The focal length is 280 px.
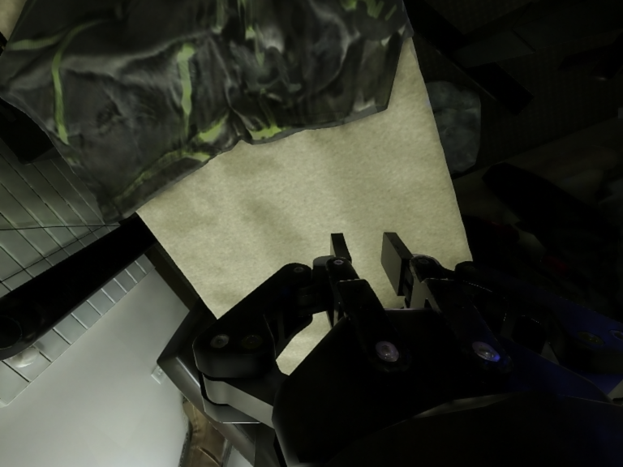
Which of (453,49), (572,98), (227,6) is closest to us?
(227,6)

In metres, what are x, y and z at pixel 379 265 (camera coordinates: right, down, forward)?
(0.084, 0.040, 0.341)

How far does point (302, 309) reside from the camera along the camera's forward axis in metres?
0.120

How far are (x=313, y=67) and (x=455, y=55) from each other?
1.028m

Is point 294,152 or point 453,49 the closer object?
point 294,152

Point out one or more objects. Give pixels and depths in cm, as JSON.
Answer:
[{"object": "tower fan", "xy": [103, 255], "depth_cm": 94.8}]

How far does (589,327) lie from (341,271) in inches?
3.16

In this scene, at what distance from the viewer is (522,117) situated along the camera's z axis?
1.163 meters

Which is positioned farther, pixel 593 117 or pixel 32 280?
pixel 593 117

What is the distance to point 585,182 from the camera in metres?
0.814

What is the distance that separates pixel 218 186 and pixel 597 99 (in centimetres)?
157.4

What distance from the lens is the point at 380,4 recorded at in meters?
0.214

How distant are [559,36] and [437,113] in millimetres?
579

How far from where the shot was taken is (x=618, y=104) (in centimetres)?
111.7

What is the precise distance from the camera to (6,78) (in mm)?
262

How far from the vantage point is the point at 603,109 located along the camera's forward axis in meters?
1.129

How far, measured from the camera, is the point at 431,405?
6.3 cm

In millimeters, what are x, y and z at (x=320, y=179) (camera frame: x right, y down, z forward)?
(9, -59, 302)
